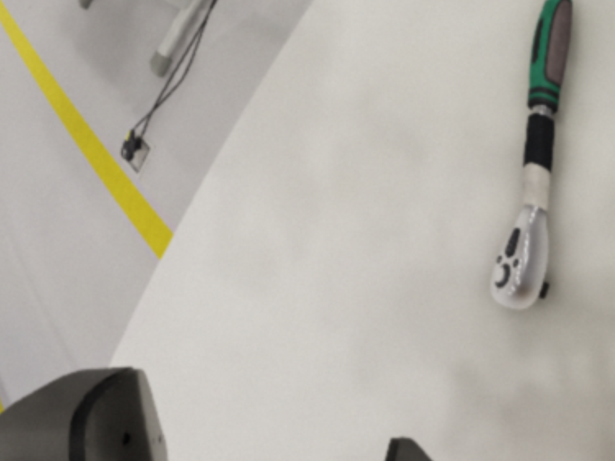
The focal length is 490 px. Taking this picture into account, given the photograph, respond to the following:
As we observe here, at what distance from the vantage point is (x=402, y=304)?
32.2 centimetres

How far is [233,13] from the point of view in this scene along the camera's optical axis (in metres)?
1.31

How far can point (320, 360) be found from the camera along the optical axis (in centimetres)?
35.4

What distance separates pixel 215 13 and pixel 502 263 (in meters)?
1.33

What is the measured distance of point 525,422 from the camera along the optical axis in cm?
27.0

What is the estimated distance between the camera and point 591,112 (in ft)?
0.85

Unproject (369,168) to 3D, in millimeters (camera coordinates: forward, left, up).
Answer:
(342, -44, 44)

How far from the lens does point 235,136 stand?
41.4cm

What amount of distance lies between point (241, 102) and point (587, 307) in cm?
113.0

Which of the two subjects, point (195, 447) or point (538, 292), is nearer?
point (538, 292)

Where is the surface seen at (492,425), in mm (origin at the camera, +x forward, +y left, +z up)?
(281, -117, -125)

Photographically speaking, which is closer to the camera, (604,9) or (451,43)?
(604,9)

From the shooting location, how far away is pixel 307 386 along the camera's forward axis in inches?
14.15

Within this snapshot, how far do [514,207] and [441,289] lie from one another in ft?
0.23

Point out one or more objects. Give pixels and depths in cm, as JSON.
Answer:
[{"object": "ratchet wrench", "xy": [525, 261], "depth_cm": 25.0}]

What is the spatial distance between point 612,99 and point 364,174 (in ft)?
0.58

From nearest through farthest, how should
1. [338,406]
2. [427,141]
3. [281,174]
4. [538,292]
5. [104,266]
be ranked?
[538,292]
[427,141]
[338,406]
[281,174]
[104,266]

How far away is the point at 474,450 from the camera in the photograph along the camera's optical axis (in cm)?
28.6
